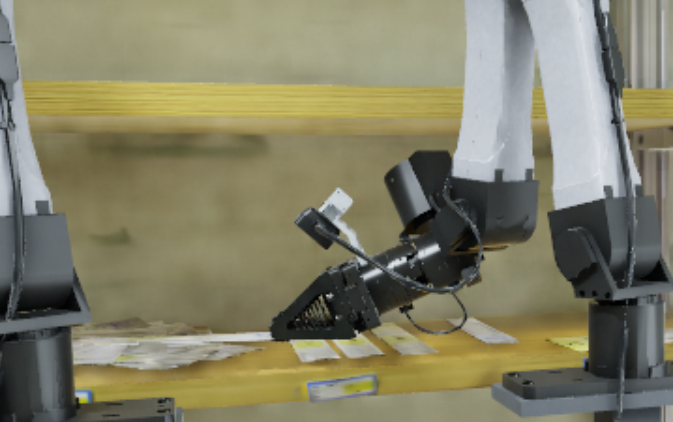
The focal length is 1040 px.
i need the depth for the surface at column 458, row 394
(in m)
1.34 m

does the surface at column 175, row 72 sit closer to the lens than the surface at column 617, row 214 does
no

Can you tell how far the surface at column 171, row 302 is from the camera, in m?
1.29 m

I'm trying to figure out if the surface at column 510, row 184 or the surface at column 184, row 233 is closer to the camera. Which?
the surface at column 510, row 184

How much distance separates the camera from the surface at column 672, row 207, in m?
1.38 m

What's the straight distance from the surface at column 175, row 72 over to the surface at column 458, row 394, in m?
0.53 m

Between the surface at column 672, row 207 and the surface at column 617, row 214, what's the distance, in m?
0.61 m

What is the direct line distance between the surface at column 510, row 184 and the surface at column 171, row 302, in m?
0.52 m

